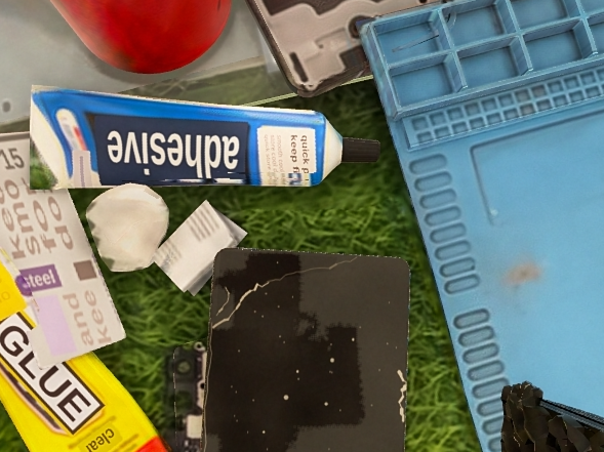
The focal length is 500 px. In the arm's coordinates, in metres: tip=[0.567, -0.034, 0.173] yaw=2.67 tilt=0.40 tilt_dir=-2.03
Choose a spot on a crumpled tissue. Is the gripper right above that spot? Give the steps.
Crumpled tissue: at (120, 218)
Where the gripper would land: (259, 360)
Error right in the image ≈ -0.052 m
Error up in the image ≈ 0.052 m
Image right, in the arm's axes = (cos(yaw), sin(yaw)) = (cos(2.67), sin(2.67)) = (-0.891, 0.454)
Image up, in the arm's axes = (-sin(yaw), cos(yaw)) = (-0.454, -0.891)
Move = error right * image right + error up * image up = -0.052 * (-0.891, 0.454) + 0.052 * (-0.454, -0.891) = (0.023, -0.070) m
New position = tip + move = (0.567, -0.034) + (0.023, -0.070) = (0.590, -0.104) m
Distance to move = sqrt(0.023^2 + (-0.070)^2) = 0.074 m
Lined up (within 0.02 m)? 0.074 >= 0.02, so no
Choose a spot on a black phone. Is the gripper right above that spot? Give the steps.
Black phone: at (289, 364)
Where the gripper would land: (259, 360)
Error right in the image ≈ 0.011 m
Error up in the image ≈ -0.002 m
Image right, in the arm's axes = (cos(yaw), sin(yaw)) = (cos(2.67), sin(2.67)) = (-0.891, 0.454)
Image up, in the arm's axes = (-sin(yaw), cos(yaw)) = (-0.454, -0.891)
Move = error right * image right + error up * image up = 0.011 * (-0.891, 0.454) + (-0.002) * (-0.454, -0.891) = (-0.009, 0.007) m
New position = tip + move = (0.567, -0.034) + (-0.009, 0.007) = (0.558, -0.027) m
Distance to move = sqrt((-0.009)^2 + 0.007^2) = 0.011 m
Lined up (within 0.02 m)? 0.011 < 0.02, so yes
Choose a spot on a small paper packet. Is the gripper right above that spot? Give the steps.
Small paper packet: at (201, 244)
Where the gripper would land: (259, 360)
Error right in the image ≈ -0.024 m
Error up in the image ≈ 0.044 m
Image right, in the arm's axes = (cos(yaw), sin(yaw)) = (cos(2.67), sin(2.67)) = (-0.891, 0.454)
Image up, in the arm's axes = (-sin(yaw), cos(yaw)) = (-0.454, -0.891)
Move = error right * image right + error up * image up = -0.024 * (-0.891, 0.454) + 0.044 * (-0.454, -0.891) = (0.001, -0.050) m
New position = tip + move = (0.567, -0.034) + (0.001, -0.050) = (0.568, -0.084) m
Distance to move = sqrt(0.001^2 + (-0.050)^2) = 0.050 m
Lined up (within 0.02 m)? 0.050 >= 0.02, so no
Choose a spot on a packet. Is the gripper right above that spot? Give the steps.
Packet: at (51, 232)
Where the gripper would land: (259, 360)
Error right in the image ≈ -0.081 m
Error up in the image ≈ 0.049 m
Image right, in the arm's axes = (cos(yaw), sin(yaw)) = (cos(2.67), sin(2.67)) = (-0.891, 0.454)
Image up, in the arm's axes = (-sin(yaw), cos(yaw)) = (-0.454, -0.891)
Move = error right * image right + error up * image up = -0.081 * (-0.891, 0.454) + 0.049 * (-0.454, -0.891) = (0.050, -0.080) m
New position = tip + move = (0.567, -0.034) + (0.050, -0.080) = (0.617, -0.114) m
Distance to move = sqrt(0.050^2 + (-0.080)^2) = 0.094 m
Lined up (within 0.02 m)? 0.094 >= 0.02, so no
